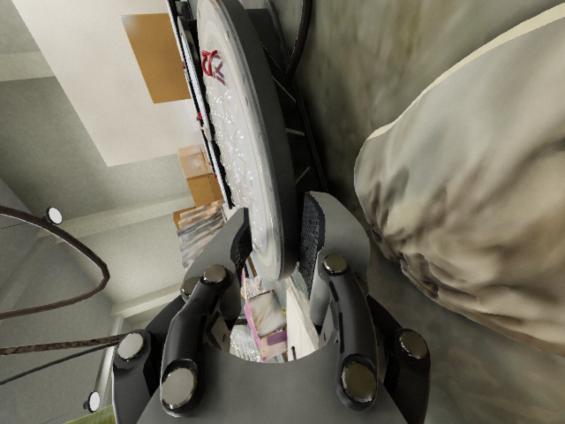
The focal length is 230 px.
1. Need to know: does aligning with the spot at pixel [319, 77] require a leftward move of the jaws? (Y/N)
N
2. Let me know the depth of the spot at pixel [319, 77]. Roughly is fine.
0.13 metres
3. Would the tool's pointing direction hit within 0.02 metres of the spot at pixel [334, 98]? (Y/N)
N
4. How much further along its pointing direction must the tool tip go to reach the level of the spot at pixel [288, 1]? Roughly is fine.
0.09 metres
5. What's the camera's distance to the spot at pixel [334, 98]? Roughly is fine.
0.12 metres
